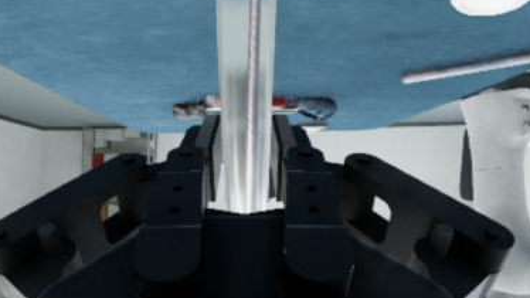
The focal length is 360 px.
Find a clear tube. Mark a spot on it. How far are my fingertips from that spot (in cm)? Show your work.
Where the fingertips would meet: at (246, 141), depth ~ 15.2 cm
Clear tube: at (240, 54), depth ~ 12.2 cm
Ahead = object depth - fingertip depth = 12.2 - 15.2 = -3.0 cm
Right of the fingertips ~ -0.1 cm
Down from the fingertips ~ -3.2 cm
Distance = sqrt(ahead**2 + right**2 + down**2) = sqrt((-3.0)**2 + (-0.1)**2 + (-3.2)**2) = 4.4 cm
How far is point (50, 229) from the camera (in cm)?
7.1
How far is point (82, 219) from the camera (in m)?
0.084
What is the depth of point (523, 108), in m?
0.553
